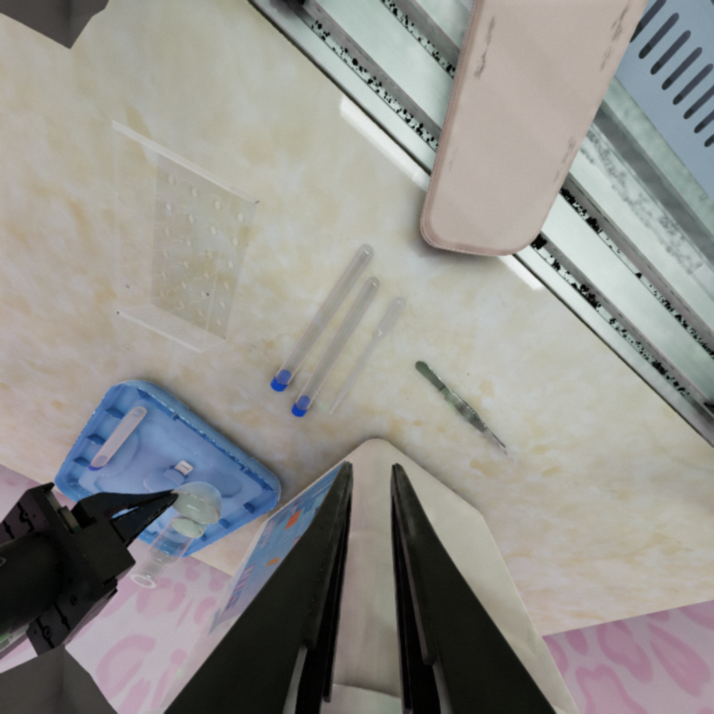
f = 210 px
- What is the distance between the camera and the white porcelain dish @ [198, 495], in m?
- 0.236 metres
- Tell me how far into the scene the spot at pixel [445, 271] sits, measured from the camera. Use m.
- 0.168 metres
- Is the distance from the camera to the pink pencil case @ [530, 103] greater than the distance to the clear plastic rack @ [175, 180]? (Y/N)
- N
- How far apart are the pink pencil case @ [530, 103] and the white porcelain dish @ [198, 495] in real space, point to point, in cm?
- 40.4 centimetres
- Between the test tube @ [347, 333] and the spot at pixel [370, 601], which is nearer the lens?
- The spot at pixel [370, 601]
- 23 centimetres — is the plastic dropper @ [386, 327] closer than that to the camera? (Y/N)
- Y
